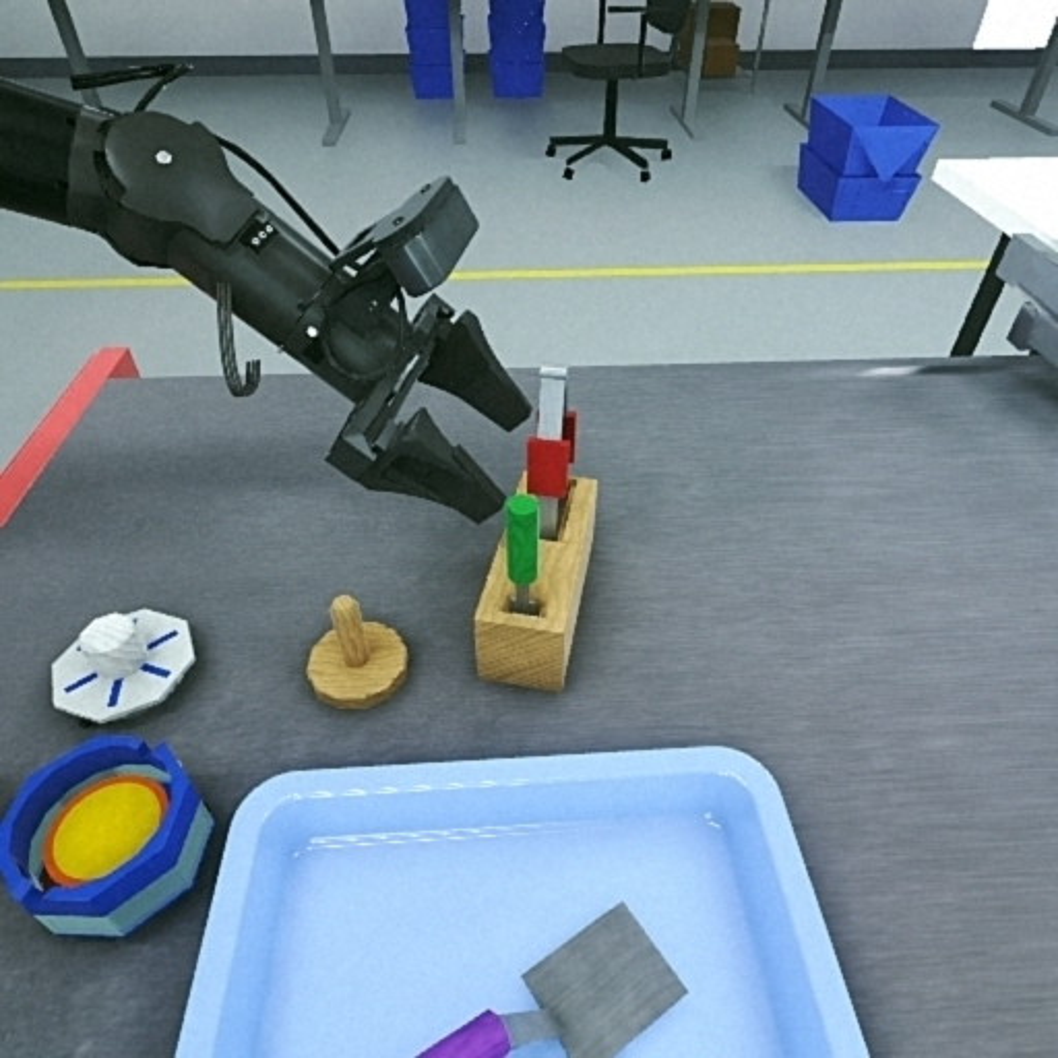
To fit around the wooden peg stand, the fingers should spread 2.3 inches.
Of the tub lid and the spatula, the more remote from the camera is the tub lid.
From the viewpoint of this photo, the green-handled utensil is 14.4 inches away.
In this image, the depth of the wooden peg stand is roughly 17.2 inches.
